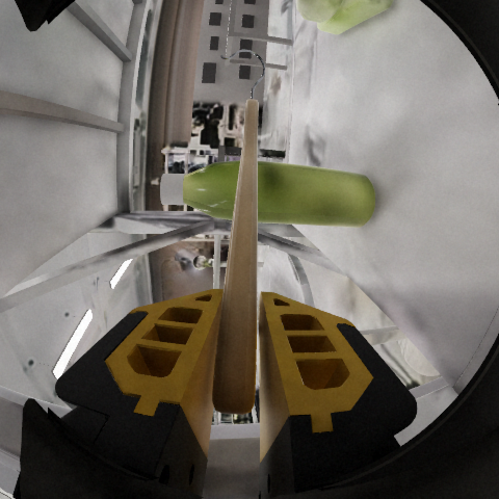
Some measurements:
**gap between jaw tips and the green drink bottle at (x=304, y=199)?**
157 millimetres

